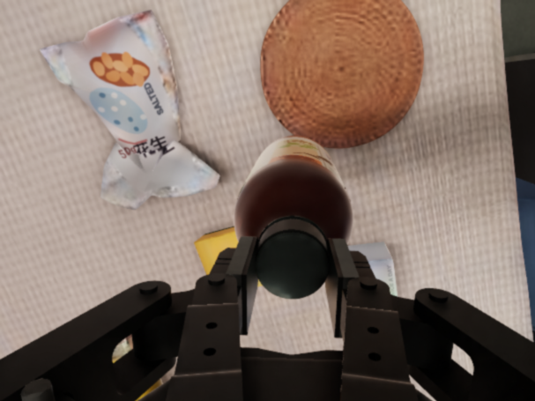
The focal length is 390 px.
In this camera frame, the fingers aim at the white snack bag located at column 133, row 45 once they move up.
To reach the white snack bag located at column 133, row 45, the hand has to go left.
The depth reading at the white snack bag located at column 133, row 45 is 357 millimetres.
